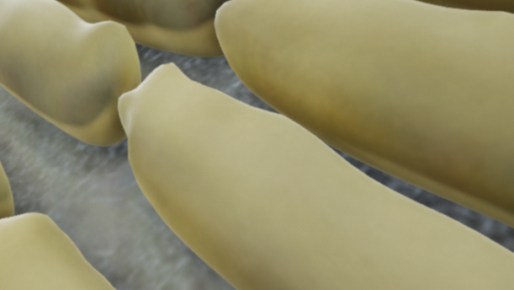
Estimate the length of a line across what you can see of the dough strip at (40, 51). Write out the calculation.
True span ≈ 3.5 cm
Edge pixels: (21, 101), (59, 2)
Span in the image = √((59 − 21)² + (101 − 2)²) = 106 px
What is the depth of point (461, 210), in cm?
9.2
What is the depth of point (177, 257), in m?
0.108
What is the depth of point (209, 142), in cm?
9.0
